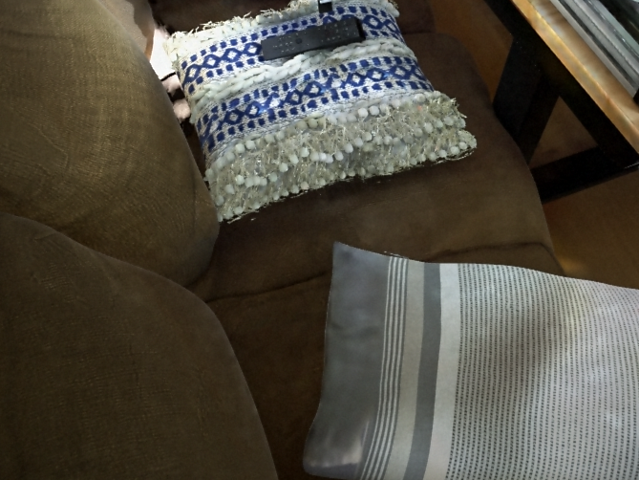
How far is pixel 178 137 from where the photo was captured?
1056mm

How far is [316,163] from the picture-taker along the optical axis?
1153 mm

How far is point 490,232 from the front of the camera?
1206 millimetres

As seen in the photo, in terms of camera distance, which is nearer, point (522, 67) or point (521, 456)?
point (521, 456)

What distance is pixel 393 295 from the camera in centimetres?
100.0

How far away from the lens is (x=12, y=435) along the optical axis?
0.621m

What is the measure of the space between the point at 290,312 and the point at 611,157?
556 mm

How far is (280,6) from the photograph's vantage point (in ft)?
4.855

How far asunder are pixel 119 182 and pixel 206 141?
30.2 cm

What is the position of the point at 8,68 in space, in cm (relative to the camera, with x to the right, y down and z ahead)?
(-40.1, -22.1, 91.1)

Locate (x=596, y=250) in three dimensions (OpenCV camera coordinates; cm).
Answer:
(68.3, 2.7, 174.6)

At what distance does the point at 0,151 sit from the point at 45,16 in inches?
10.99

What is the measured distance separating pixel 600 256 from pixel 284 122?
96.7cm

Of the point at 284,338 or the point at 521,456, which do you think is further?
the point at 284,338

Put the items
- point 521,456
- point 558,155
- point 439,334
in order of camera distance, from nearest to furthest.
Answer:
point 521,456 → point 439,334 → point 558,155

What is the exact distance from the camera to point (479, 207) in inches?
48.23

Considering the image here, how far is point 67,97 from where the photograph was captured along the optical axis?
933 mm
